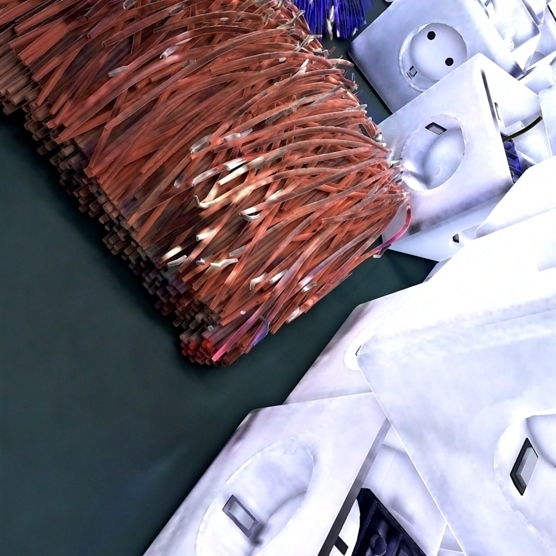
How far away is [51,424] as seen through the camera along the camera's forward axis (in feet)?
0.451

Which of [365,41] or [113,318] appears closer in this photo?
[113,318]

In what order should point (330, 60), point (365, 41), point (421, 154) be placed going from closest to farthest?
point (330, 60) → point (421, 154) → point (365, 41)

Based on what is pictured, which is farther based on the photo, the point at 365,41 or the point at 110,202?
the point at 365,41

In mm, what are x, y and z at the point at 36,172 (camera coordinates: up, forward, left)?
(35, 157, 81)

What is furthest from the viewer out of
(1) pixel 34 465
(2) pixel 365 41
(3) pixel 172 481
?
(2) pixel 365 41

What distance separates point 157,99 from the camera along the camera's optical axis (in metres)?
0.155

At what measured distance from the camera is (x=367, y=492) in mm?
126

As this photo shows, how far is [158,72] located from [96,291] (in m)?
0.076

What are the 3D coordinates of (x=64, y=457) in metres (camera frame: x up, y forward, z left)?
(-0.053, 0.137, 0.063)

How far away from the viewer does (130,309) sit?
162 mm

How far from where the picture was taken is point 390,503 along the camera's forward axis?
0.129 metres

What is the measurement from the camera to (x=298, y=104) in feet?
0.594

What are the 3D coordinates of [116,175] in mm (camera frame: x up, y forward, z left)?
(33, 150, 52)

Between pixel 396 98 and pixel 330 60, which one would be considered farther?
pixel 396 98

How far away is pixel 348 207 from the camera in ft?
0.645

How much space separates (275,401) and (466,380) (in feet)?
0.351

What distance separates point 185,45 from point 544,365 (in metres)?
0.148

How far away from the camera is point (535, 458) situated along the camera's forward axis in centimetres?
10.3

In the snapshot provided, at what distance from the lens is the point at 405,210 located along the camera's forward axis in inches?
9.64

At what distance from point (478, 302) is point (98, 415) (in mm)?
116

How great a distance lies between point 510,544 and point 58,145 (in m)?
0.176

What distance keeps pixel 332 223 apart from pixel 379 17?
0.161m
